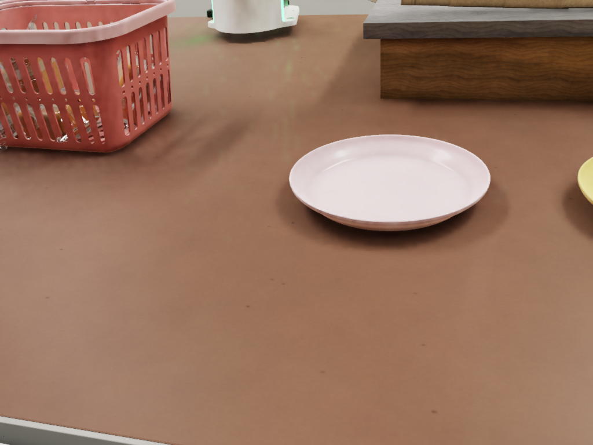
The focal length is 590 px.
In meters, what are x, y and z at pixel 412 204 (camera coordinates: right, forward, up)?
(0.108, 0.553, 0.016)

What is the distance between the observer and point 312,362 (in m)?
0.389

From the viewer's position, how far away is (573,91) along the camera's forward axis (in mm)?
763

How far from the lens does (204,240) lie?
1.740 feet

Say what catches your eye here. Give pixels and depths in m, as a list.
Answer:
- small pink basket (102, 60): 0.658 m
- pale pink plate (386, 175): 0.609 m

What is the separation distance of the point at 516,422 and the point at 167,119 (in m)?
0.618

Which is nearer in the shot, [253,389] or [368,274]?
[253,389]

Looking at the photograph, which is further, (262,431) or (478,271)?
(478,271)

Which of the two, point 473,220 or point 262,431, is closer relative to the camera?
point 262,431

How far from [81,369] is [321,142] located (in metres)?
0.405

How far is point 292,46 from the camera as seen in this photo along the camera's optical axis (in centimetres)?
111.6

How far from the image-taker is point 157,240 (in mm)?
537

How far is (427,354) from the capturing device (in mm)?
388

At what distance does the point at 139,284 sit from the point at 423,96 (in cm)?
50.0

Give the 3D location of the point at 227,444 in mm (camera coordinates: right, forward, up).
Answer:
(-39, 337, -126)

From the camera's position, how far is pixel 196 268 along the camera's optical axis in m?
0.493

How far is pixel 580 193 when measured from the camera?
55.9cm

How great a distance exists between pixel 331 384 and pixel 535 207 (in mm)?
285
